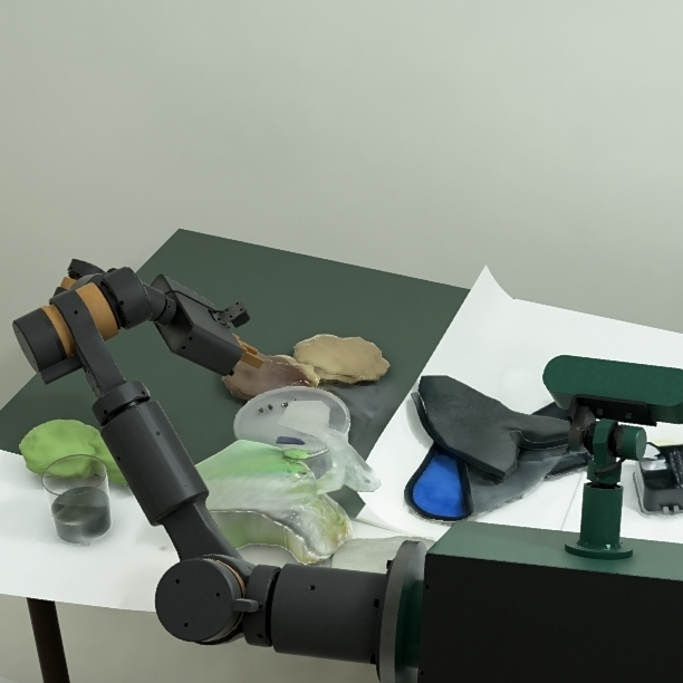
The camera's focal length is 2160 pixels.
In camera coordinates, the drinking glass seen at x=70, y=510 has a depth of 9.1 feet.
Along the camera's viewing axis, pixel x=268, y=75 is 10.8 feet out.
Seen from the camera, pixel x=213, y=609 lies at a depth of 7.1 feet.
From the viewpoint of this photo, pixel x=329, y=154 is 11.0 feet away.
Taking depth into account, pixel x=27, y=666 and the drinking glass seen at x=70, y=510 are 3.6 feet apart.
